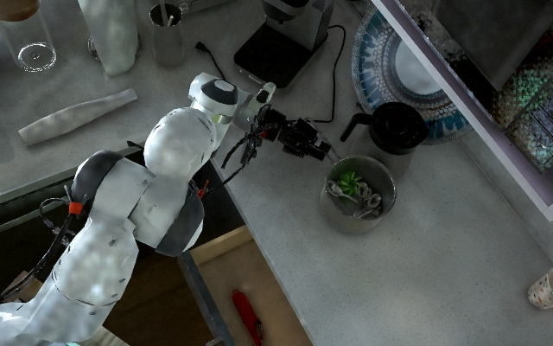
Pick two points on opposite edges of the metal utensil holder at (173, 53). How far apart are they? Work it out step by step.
Actual span ≈ 7.8 cm
Edge pixels: (152, 36), (182, 34)
Span in the image = √((182 - 152)² + (36 - 34)²) = 30 px
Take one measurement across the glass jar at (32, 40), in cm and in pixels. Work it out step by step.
Actual span ≈ 10.4 cm
Edge pixels: (9, 49), (50, 34)
Span in the image = √((50 - 9)² + (49 - 34)²) = 44 px
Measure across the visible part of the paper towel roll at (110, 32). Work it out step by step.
Actual span ≈ 12.4 cm
Edge pixels: (92, 39), (135, 23)
Span in the image = √((135 - 92)² + (39 - 23)²) = 46 px
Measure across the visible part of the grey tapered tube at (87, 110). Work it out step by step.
Actual span ≈ 29.1 cm
Edge pixels: (22, 139), (134, 91)
Span in the image = √((134 - 22)² + (139 - 91)²) = 122 px
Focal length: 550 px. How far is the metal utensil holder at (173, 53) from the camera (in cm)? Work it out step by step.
Distance = focal length × actual span / span in the image = 550 × 7.8 / 30 = 143.0 cm
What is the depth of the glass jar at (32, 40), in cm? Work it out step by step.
Distance = focal length × actual span / span in the image = 550 × 10.4 / 44 = 130.0 cm
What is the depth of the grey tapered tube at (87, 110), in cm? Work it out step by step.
Distance = focal length × actual span / span in the image = 550 × 29.1 / 122 = 131.2 cm
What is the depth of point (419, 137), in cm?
131.0
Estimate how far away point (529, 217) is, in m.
1.376
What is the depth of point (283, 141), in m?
1.315
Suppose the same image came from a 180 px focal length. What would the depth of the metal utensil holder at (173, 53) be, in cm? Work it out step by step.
Distance = focal length × actual span / span in the image = 180 × 7.8 / 30 = 46.8 cm
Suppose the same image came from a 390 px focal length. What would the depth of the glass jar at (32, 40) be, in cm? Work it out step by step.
Distance = focal length × actual span / span in the image = 390 × 10.4 / 44 = 92.2 cm
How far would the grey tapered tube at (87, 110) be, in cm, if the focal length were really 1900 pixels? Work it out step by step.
Distance = focal length × actual span / span in the image = 1900 × 29.1 / 122 = 453.2 cm
